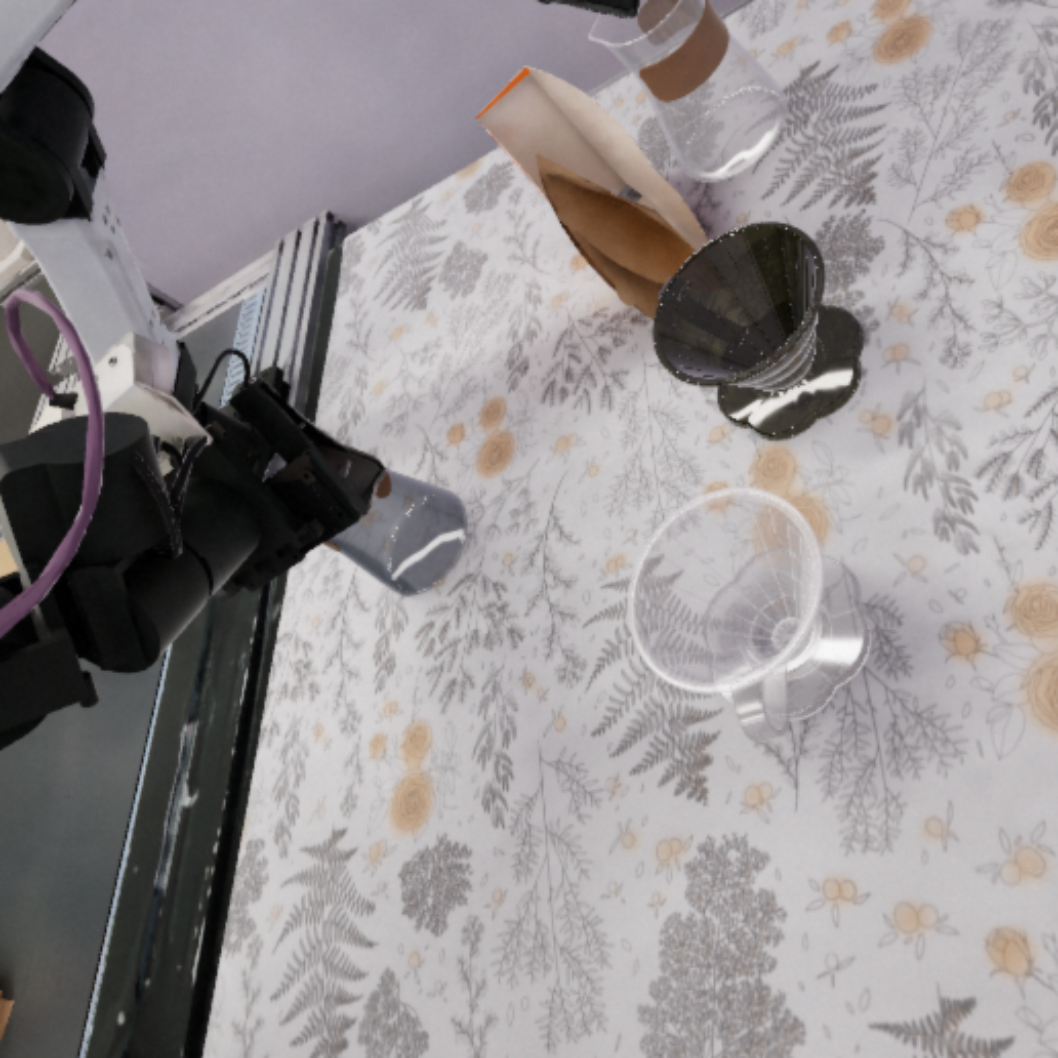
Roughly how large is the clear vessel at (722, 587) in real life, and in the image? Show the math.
True size ≈ 12.5 cm
Endpoints: (660, 525), (832, 697)
Apparent size = √((832 - 660)² + (697 - 525)²) = 243 px
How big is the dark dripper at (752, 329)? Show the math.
True size ≈ 12.5 cm
Endpoints: (705, 245), (808, 428)
Apparent size = √((808 - 705)² + (428 - 245)²) = 210 px
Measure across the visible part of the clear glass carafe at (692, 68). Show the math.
True size ≈ 6.9 cm
Endpoints: (648, 100), (734, 39)
Apparent size = √((734 - 648)² + (100 - 39)²) = 105 px
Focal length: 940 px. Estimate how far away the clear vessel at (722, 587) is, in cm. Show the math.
Distance = focal length · true size / apparent size = 940 · 12.5 / 243 = 48.4 cm
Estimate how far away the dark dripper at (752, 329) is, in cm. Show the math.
Distance = focal length · true size / apparent size = 940 · 12.5 / 210 = 56.0 cm
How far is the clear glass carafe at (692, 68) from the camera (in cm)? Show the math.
Distance = focal length · true size / apparent size = 940 · 6.9 / 105 = 61.8 cm
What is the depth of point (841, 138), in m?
0.648
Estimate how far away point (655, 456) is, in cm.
63.2
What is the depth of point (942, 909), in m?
0.427
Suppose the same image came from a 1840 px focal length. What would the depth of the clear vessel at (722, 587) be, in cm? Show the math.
Distance = focal length · true size / apparent size = 1840 · 12.5 / 243 = 94.7 cm
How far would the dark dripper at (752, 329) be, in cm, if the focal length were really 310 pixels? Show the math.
Distance = focal length · true size / apparent size = 310 · 12.5 / 210 = 18.5 cm
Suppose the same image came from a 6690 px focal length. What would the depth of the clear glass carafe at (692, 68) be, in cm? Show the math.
Distance = focal length · true size / apparent size = 6690 · 6.9 / 105 = 439.6 cm
